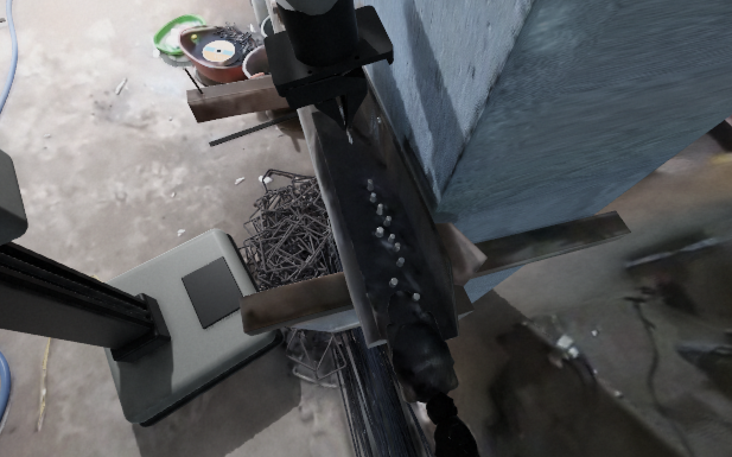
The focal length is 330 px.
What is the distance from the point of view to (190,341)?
40.60 inches

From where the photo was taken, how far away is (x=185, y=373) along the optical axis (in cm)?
99.2

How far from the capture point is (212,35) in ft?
5.864

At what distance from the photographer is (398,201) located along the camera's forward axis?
353 millimetres

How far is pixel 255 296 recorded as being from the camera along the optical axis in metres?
0.408

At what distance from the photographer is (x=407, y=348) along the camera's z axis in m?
0.280

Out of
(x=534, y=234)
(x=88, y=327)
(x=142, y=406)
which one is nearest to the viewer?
(x=534, y=234)

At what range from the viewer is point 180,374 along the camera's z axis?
3.246ft

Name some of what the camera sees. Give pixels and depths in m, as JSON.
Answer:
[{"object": "brown beam", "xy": [542, 249], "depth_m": 0.504}, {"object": "cutting disc", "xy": [211, 45], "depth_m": 1.736}, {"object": "black studded board", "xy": [422, 286], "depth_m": 0.312}, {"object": "reddish-brown basin", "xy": [235, 70], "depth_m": 1.681}]

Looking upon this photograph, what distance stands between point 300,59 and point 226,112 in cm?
35.7

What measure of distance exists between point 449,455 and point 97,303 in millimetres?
838

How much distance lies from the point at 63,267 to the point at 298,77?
0.755 meters

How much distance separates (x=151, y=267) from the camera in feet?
3.696

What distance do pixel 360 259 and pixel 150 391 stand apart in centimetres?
100.0

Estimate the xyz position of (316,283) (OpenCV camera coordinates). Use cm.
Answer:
(-6.3, 7.0, 42.4)

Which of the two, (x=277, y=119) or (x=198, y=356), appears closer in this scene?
(x=198, y=356)

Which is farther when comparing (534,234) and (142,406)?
(142,406)

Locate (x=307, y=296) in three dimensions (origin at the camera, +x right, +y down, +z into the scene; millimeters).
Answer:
(-72, 85, 416)
